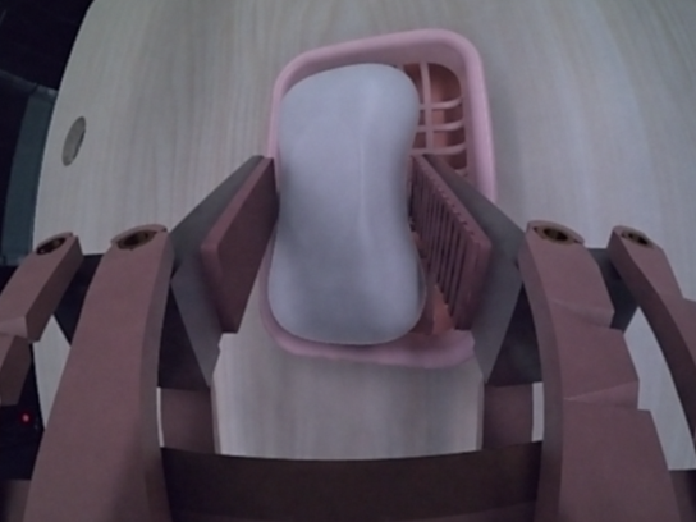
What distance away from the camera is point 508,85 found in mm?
130

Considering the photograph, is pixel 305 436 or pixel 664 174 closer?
pixel 664 174

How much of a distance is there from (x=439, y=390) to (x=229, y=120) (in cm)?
17.1

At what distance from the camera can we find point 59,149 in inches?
10.54

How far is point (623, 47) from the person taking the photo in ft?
0.361

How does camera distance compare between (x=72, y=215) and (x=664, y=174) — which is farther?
(x=72, y=215)

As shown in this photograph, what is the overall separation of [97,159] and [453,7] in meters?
0.271

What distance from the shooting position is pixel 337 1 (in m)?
0.163

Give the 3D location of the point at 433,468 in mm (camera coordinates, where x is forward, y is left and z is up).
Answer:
(23, -6, -15)

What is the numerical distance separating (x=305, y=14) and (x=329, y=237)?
154 millimetres

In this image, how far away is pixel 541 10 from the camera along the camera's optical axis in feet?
0.409

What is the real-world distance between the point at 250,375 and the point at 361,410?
0.058 metres

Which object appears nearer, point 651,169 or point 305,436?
point 651,169

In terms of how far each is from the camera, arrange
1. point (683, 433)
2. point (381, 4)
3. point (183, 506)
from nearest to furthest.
1. point (183, 506)
2. point (683, 433)
3. point (381, 4)

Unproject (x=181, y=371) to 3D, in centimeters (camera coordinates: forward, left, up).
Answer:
(5.1, 2.7, -1.8)

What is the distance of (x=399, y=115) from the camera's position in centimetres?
9.9

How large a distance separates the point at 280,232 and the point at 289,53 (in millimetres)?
124

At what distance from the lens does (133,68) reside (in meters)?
0.227

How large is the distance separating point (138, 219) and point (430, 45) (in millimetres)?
194

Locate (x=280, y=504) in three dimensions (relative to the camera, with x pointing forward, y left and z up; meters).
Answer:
(0.020, 0.005, -0.017)

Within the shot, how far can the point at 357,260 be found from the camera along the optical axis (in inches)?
3.68

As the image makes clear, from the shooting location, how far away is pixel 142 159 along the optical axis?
20.6 cm

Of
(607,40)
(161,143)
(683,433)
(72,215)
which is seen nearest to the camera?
(683,433)
